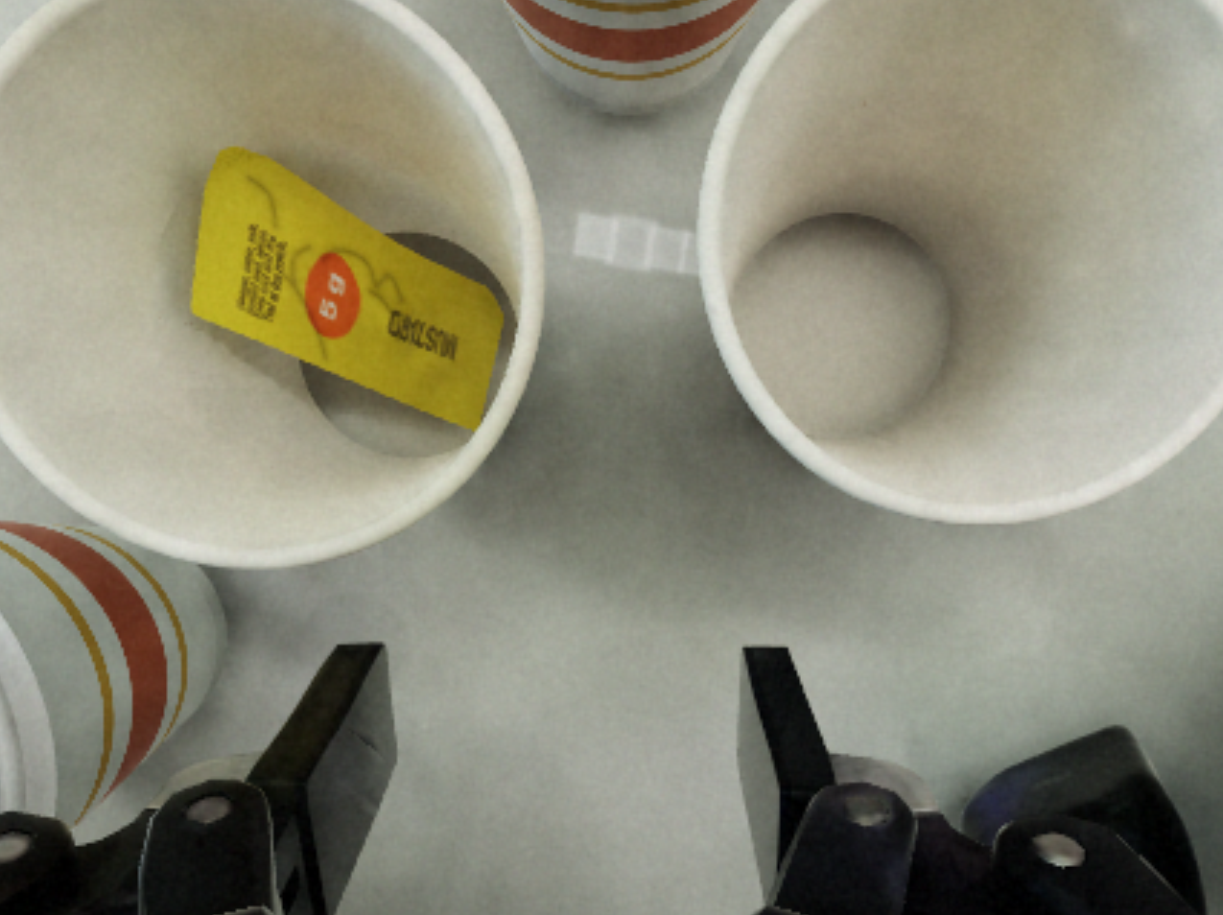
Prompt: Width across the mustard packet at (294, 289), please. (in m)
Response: 0.032 m or so.

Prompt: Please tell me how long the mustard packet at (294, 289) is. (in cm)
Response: Best guess, 7.4 cm.

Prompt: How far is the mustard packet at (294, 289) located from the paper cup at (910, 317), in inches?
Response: Roughly 6.0 in in a straight line.

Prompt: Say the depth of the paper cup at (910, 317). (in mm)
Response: 247 mm, roughly.

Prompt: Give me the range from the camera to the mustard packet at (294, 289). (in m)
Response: The mustard packet at (294, 289) sits about 0.201 m away.

